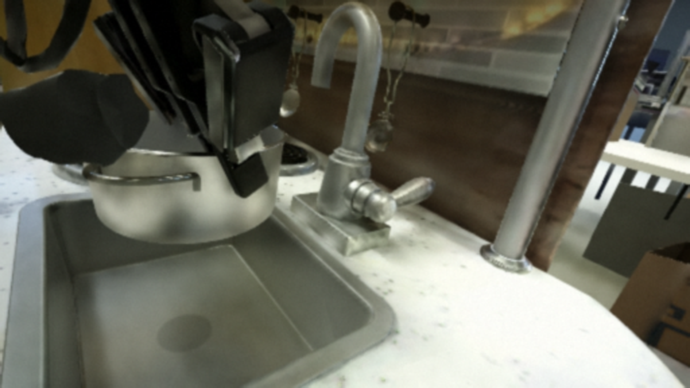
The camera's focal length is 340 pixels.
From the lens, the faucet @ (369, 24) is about 259 millimeters away.
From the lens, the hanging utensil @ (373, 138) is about 382 millimeters away.
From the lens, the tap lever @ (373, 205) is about 264 millimeters away.
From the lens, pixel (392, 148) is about 433 millimeters away.
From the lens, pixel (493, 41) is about 296 millimeters away.
